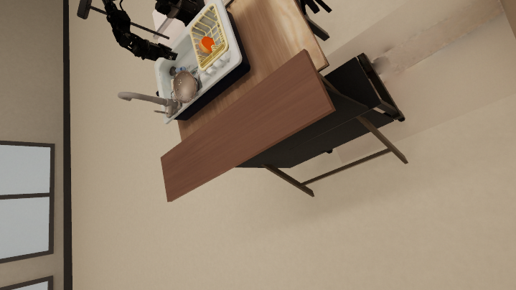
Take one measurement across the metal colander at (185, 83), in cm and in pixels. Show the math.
Physical span ≈ 10.1 cm
Edges: (185, 70), (185, 103)
Span in the image = 103 − 70 = 33 px
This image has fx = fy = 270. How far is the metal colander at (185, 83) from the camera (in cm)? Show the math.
Distance from the camera = focal length × physical span ÷ span in the image = 270 × 10.1 ÷ 33 = 82.6 cm
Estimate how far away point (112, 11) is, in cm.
76.9
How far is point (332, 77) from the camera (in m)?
1.042
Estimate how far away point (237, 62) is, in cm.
74.8
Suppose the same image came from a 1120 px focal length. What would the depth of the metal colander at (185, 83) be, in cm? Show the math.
Distance from the camera = focal length × physical span ÷ span in the image = 1120 × 10.1 ÷ 33 = 342.8 cm
